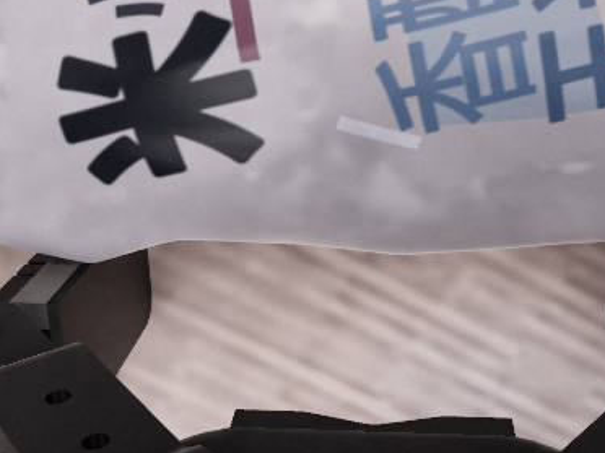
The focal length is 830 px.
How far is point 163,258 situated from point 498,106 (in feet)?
0.245

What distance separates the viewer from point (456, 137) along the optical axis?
0.103 metres

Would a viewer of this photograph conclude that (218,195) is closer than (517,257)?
Yes

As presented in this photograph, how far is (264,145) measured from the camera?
0.105 meters

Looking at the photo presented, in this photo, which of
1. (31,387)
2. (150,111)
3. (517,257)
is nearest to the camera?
(31,387)

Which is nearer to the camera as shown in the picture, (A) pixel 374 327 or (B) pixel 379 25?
(B) pixel 379 25

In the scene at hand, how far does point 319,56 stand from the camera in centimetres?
10.1

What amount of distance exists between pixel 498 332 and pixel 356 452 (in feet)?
0.247

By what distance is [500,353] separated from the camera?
0.155 meters

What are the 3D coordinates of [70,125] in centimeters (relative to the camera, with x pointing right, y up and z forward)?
(-2.9, 1.3, 11.1)

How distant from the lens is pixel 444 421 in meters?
0.090

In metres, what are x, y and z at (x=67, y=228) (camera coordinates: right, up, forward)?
(-0.032, 0.000, 0.120)

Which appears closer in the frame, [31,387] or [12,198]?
[31,387]

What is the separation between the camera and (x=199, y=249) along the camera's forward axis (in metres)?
0.152

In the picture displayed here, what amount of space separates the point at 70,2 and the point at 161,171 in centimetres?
2.3

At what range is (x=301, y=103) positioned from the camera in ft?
0.337

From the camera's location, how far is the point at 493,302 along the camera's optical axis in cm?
15.1

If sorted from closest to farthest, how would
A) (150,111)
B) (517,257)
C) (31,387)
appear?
(31,387) < (150,111) < (517,257)

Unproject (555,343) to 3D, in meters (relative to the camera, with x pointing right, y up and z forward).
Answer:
(0.048, -0.022, 0.153)

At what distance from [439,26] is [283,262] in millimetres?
63

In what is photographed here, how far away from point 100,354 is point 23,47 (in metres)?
0.047

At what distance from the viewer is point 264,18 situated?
101mm

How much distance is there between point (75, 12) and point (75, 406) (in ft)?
0.167
